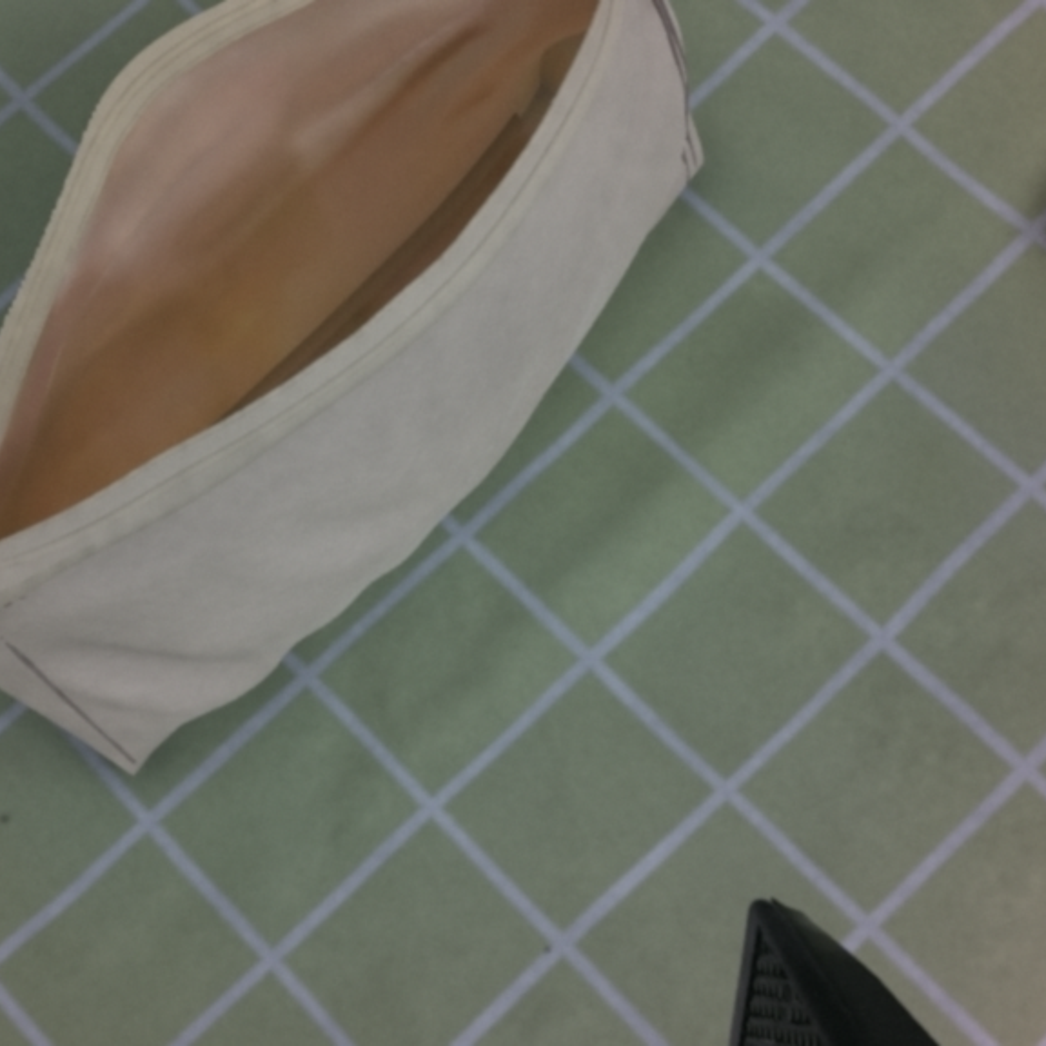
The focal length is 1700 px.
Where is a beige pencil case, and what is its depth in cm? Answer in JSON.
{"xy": [122, 489], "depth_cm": 28.3}
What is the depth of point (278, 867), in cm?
36.8
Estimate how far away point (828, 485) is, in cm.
38.0
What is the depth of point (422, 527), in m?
0.337
